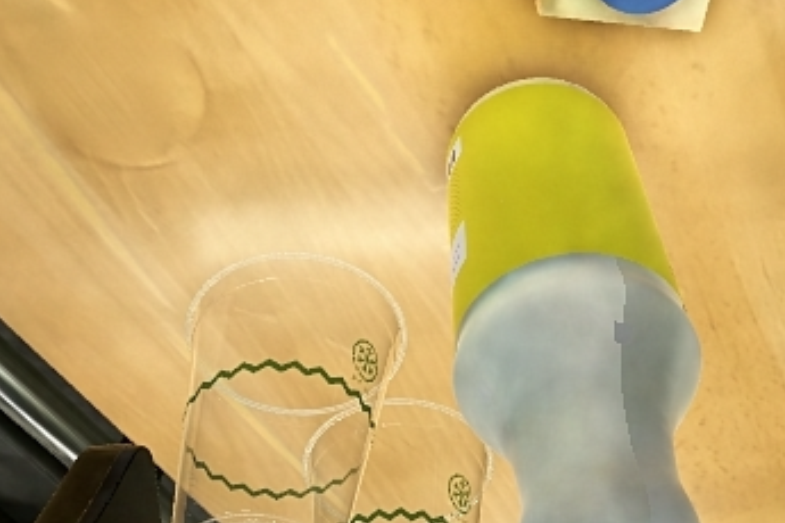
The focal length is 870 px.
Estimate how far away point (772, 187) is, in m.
0.361
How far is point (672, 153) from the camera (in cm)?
34.9
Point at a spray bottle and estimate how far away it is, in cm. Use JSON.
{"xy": [569, 264], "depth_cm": 22.8}
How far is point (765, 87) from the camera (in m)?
0.337
